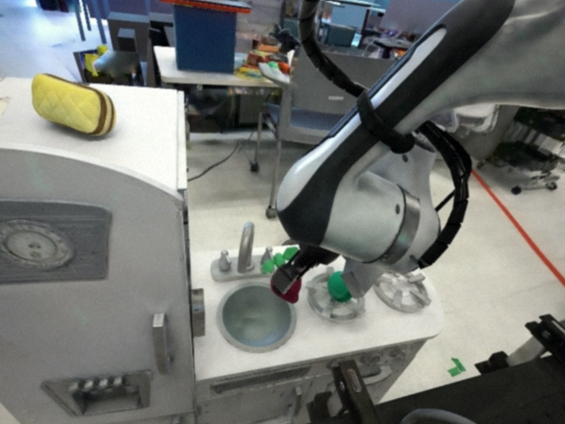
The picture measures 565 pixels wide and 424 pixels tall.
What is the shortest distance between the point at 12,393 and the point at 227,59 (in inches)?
58.56

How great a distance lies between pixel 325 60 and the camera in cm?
26.3

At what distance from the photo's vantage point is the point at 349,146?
0.26m

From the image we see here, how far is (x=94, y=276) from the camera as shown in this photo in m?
0.31

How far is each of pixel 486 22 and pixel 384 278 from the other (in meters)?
0.62

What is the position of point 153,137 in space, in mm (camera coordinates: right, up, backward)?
(-157, 90, -377)

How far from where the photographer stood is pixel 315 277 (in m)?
0.73

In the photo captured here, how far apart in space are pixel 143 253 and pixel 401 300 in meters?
0.58

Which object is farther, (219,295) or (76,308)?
(219,295)

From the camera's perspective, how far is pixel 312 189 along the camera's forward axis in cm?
28.3

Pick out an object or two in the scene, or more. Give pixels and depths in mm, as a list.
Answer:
- blue box (198,42): 1443 mm
- sink bowl (269,314): 700 mm
- orange tray (224,7): 1401 mm

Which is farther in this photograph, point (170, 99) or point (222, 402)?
point (222, 402)

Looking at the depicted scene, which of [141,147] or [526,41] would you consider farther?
[141,147]

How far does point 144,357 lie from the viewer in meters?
0.42

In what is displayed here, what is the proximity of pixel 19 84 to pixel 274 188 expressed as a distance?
1.16 meters

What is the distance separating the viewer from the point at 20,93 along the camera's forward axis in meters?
0.42

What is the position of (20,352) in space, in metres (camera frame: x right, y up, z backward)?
(-0.310, -0.166, -0.367)

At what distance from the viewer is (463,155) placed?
12.30 inches
